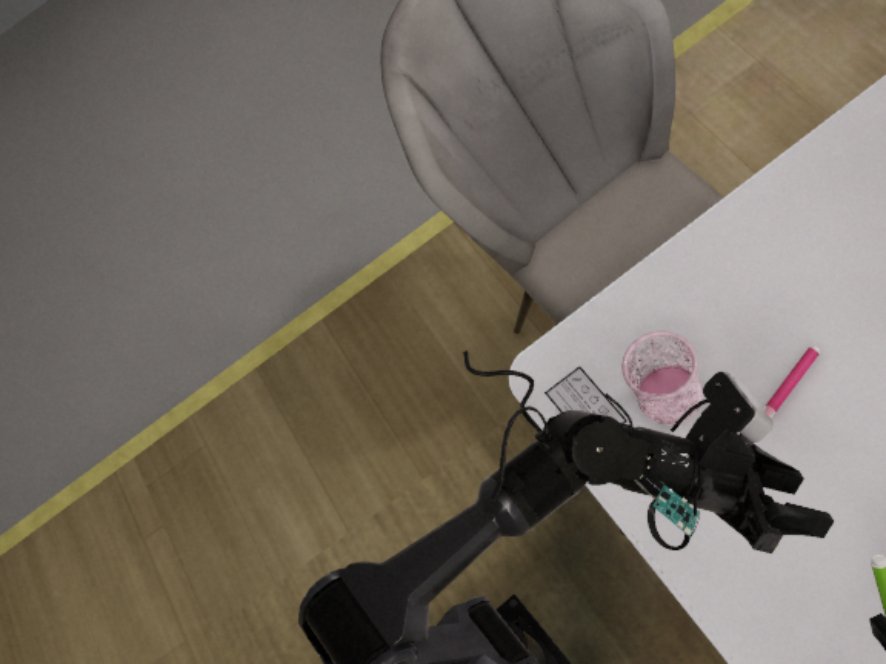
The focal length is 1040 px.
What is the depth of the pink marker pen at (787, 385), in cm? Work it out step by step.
Real size ≈ 9.2 cm
Edges: (772, 407), (816, 347)
Size in pixels = sqrt((816 - 772)^2 + (407 - 347)^2) = 74 px
Depth = focal length * real size / size in pixels = 1040 * 9.2 / 74 = 129.3 cm
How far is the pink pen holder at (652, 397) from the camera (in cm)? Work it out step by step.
Real size ≈ 8.2 cm
Edges: (635, 392), (698, 357)
Size in pixels = sqrt((698 - 635)^2 + (392 - 357)^2) = 72 px
Depth = focal length * real size / size in pixels = 1040 * 8.2 / 72 = 118.4 cm
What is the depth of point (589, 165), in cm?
177.7
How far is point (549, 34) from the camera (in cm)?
163.9
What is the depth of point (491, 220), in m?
1.707
